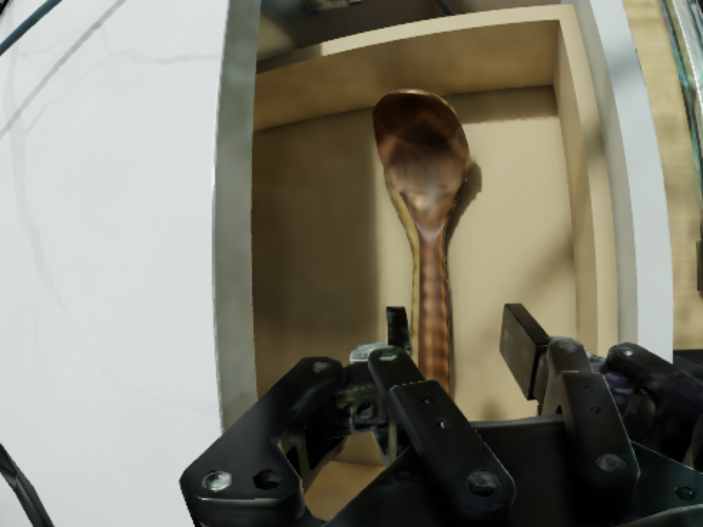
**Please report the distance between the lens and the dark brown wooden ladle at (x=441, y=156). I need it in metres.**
0.335

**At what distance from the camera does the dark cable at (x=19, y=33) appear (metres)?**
0.221

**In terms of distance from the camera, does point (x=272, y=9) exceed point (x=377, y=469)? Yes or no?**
No.

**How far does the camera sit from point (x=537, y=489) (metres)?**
0.068

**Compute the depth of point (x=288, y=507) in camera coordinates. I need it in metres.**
0.069

